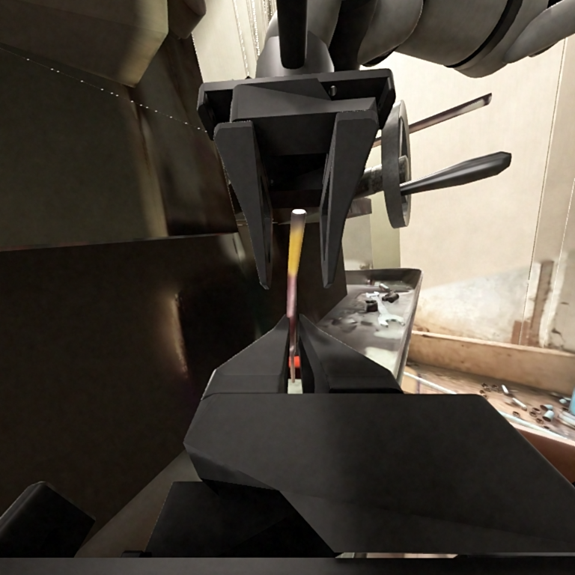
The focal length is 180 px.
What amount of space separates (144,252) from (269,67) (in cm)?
15.2

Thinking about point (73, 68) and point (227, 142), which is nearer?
point (227, 142)

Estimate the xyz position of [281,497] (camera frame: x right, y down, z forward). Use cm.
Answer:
(-0.2, 7.0, 6.0)

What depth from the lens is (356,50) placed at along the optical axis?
13.1cm

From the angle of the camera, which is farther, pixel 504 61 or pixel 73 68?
pixel 504 61

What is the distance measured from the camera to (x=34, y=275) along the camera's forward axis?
0.108 metres

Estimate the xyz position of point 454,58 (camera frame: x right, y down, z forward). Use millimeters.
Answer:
(188, -257, 201)

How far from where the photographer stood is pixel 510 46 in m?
0.207

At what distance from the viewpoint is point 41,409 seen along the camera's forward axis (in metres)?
0.110

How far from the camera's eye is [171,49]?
15.0 centimetres

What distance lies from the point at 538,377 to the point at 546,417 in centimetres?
18.5

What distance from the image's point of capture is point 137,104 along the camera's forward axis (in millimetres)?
131

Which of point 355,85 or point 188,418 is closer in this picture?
point 355,85

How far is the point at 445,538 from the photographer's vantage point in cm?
2.5

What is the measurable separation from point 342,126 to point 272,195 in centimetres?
6.5

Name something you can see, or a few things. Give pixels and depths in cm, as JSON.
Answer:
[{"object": "grey handwheel", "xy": [385, 178], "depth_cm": 18.5}, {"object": "silver open ended spanner", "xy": [383, 317], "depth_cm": 34.2}, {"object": "metal lever", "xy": [483, 102], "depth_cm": 32.1}]

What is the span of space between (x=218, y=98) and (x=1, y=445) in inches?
8.82

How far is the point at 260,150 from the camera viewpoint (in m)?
0.100
